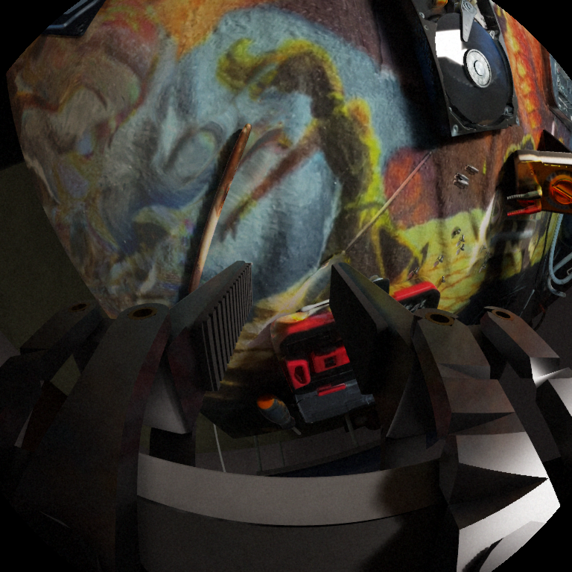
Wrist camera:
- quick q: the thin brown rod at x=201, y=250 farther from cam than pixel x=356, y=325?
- Yes
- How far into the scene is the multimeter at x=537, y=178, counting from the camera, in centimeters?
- 12.1cm
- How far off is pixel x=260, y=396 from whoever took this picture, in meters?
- 0.263m
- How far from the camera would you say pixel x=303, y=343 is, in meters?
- 0.202m
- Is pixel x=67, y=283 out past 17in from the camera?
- Yes
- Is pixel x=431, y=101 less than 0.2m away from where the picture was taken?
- Yes
